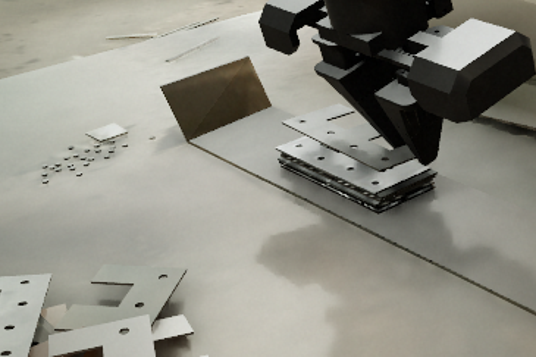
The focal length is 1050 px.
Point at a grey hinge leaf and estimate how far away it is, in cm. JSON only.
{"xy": [345, 137], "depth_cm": 67.4}
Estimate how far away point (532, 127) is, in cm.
74.6
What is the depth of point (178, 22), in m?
1.095
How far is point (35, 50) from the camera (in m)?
1.033
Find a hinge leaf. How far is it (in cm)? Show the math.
Location: (80, 338)
Edges: (48, 335), (152, 335)
Span in pixels = 152 - 48 = 104 px
Real span: about 5.2 cm
Depth = focal length * real span / span in pixels = 1050 * 5.2 / 104 = 52.5 cm
